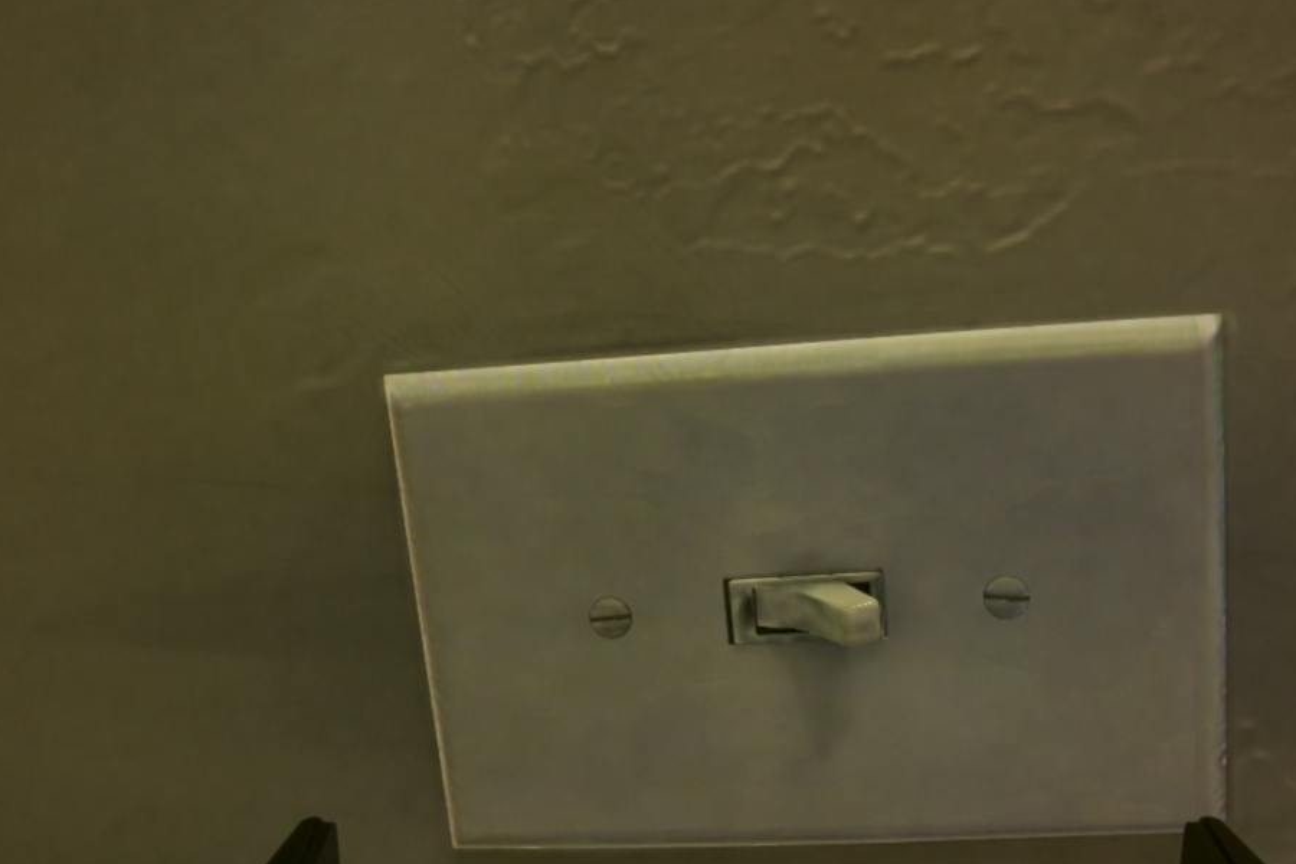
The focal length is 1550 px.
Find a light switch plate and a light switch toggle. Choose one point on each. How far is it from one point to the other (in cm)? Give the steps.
Light switch plate: pixel (556, 522), depth ≈ 24.0 cm
Light switch toggle: pixel (812, 611), depth ≈ 23.1 cm
Gap in the image plane ≈ 4.1 cm
Depth gap = 24.0 - 23.1 = 0.9 cm
Total distance = √(gap in the image plane² + depth gap²) = √(4.1² + 0.9²) = 4.2 cm
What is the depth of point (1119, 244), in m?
0.219
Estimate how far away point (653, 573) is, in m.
0.241
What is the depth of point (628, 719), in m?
0.247
